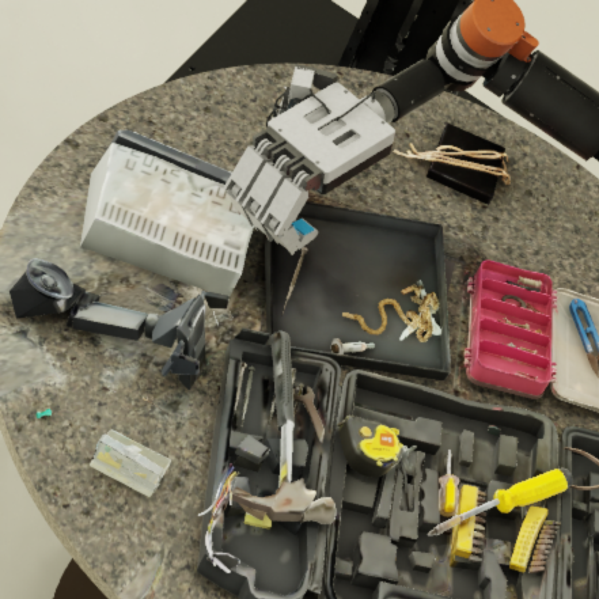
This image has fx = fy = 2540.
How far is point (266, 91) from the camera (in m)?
3.249
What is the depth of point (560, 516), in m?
2.967
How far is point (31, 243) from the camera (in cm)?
298.6
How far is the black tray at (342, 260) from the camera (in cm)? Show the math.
Physical size ~ 23.5 cm
Edge pixels: (265, 273), (446, 302)
Size in the image = sqrt((446 - 265)**2 + (302 - 273)**2) = 183 px
Depth = focal length * physical size / size in the image = 2540 * 23.5 / 183 = 326.2 cm
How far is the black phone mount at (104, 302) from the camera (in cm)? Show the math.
Physical size ~ 22.0 cm
Edge pixels: (24, 272), (205, 341)
Size in the image = sqrt((205 - 24)**2 + (341 - 272)**2) = 194 px
Depth = focal length * physical size / size in the image = 2540 * 22.0 / 194 = 288.0 cm
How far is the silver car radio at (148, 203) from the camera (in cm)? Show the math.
Physical size ~ 20.4 cm
Edge pixels: (89, 183), (249, 238)
Size in the image = sqrt((249 - 89)**2 + (238 - 183)**2) = 169 px
Depth = focal length * physical size / size in the image = 2540 * 20.4 / 169 = 306.6 cm
